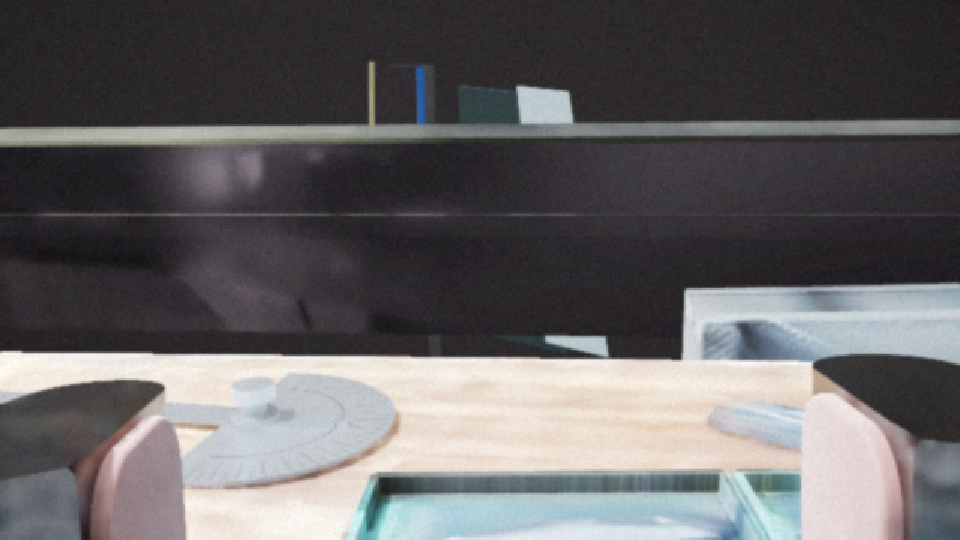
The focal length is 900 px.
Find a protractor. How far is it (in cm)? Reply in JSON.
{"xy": [347, 422], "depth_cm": 29.2}
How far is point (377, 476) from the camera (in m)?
0.243
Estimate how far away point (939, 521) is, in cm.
9.6
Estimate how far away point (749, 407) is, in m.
0.300
